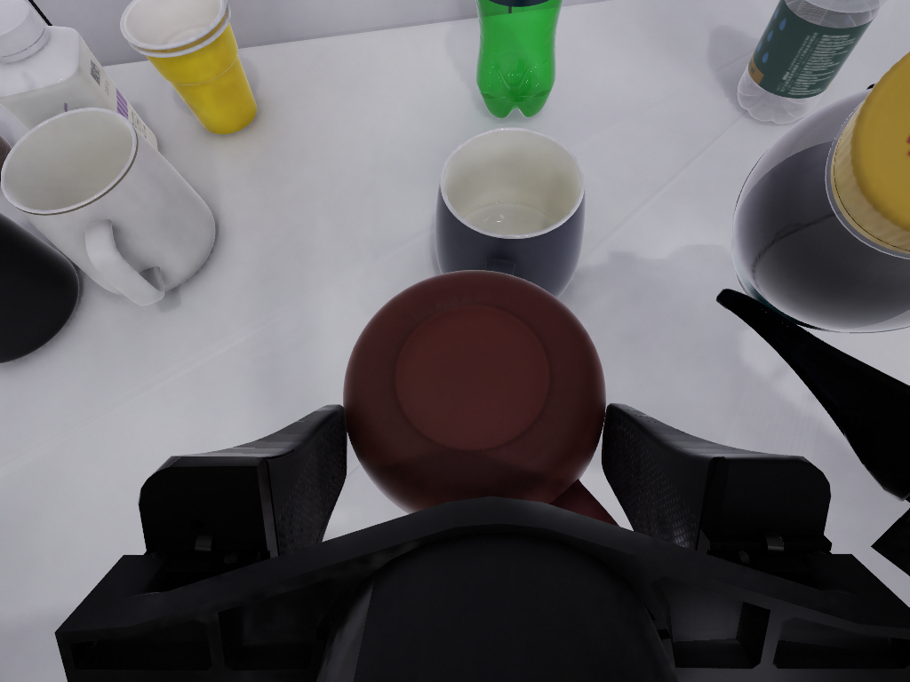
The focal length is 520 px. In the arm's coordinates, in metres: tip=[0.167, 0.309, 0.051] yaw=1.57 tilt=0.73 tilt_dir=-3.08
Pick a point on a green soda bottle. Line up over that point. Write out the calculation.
Green soda bottle: at (505, 72)
Going straight down, the gripper lands at: (480, 497)
Error right in the image ≈ 0.024 m
Error up in the image ≈ 0.291 m
Image right, in the arm's axes = (cos(yaw), sin(yaw)) = (cos(1.57), sin(1.57)) = (0.001, 1.000)
Image up, in the arm's axes = (-sin(yaw), cos(yaw)) = (-1.000, 0.001)
Move = error right × image right + error up × image up = 0.024 × (0.001, 1.000) + 0.291 × (-1.000, 0.001) = (-0.291, 0.024) m
New position = tip + move = (0.167, 0.309) + (-0.291, 0.024) = (-0.124, 0.333) m
Distance to move = √((-0.291)² + 0.024²) = 0.292 m
Lined up to begin with (within 0.02 m)? 0.292 ≥ 0.02, so no
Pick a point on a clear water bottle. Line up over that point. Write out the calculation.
Clear water bottle: at (806, 51)
Going straight down, the gripper lands at: (480, 497)
Error right in the image ≈ 0.223 m
Error up in the image ≈ 0.276 m
Image right, in the arm's axes = (cos(yaw), sin(yaw)) = (cos(1.57), sin(1.57)) = (0.001, 1.000)
Image up, in the arm's axes = (-sin(yaw), cos(yaw)) = (-1.000, 0.001)
Move = error right × image right + error up × image up = 0.223 × (0.001, 1.000) + 0.276 × (-1.000, 0.001) = (-0.276, 0.223) m
New position = tip + move = (0.167, 0.309) + (-0.276, 0.223) = (-0.109, 0.532) m
Distance to move = √((-0.276)² + 0.223²) = 0.355 m
Lined up to begin with (within 0.02 m)? 0.355 ≥ 0.02, so no
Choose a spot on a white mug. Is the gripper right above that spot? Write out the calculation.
White mug: at (150, 225)
Going straight down, the gripper lands at: (480, 497)
Error right in the image ≈ -0.203 m
Error up in the image ≈ 0.159 m
Image right, in the arm's axes = (cos(yaw), sin(yaw)) = (cos(1.57), sin(1.57)) = (0.001, 1.000)
Image up, in the arm's axes = (-sin(yaw), cos(yaw)) = (-1.000, 0.001)
Move = error right × image right + error up × image up = -0.203 × (0.001, 1.000) + 0.159 × (-1.000, 0.001) = (-0.159, -0.203) m
New position = tip + move = (0.167, 0.309) + (-0.159, -0.203) = (0.008, 0.106) m
Distance to move = √((-0.159)² + (-0.203)²) = 0.258 m
Lined up (within 0.02 m)? 0.258 ≥ 0.02, so no
